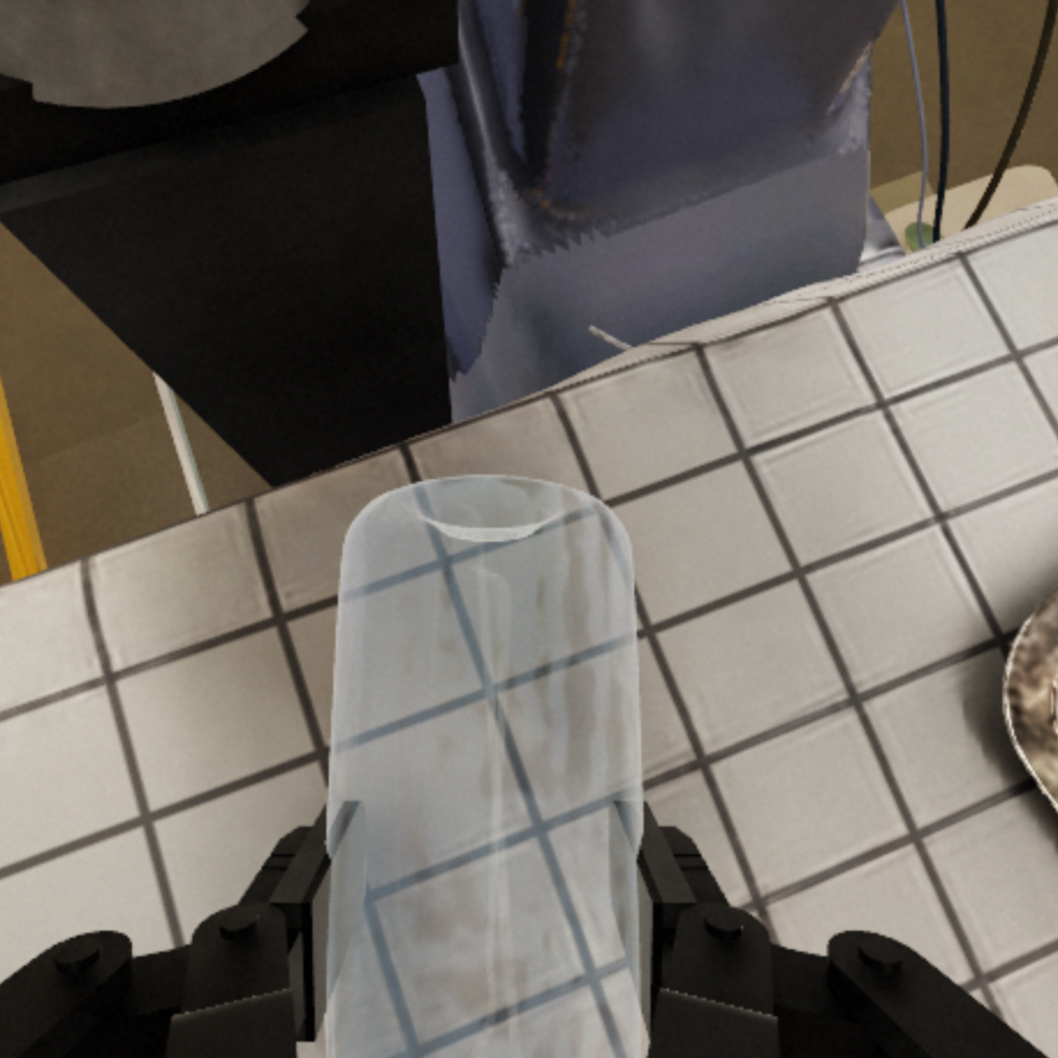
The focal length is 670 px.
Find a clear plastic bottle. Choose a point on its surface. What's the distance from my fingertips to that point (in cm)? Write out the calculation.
Where the fingertips would meet: pixel (487, 855), depth ≈ 13.2 cm
Clear plastic bottle: pixel (438, 725), depth ≈ 10.2 cm
Ahead = object depth - fingertip depth = 10.2 - 13.2 = -3.0 cm
Right of the fingertips ≈ -0.7 cm
Down from the fingertips ≈ -3.4 cm
Straight-line distance = √(ahead² + right² + down²) = √((-3.0)² + (-0.7)² + (-3.4)²) = 4.6 cm
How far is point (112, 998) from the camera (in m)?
0.083
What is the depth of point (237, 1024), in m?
0.068
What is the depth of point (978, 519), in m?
0.198
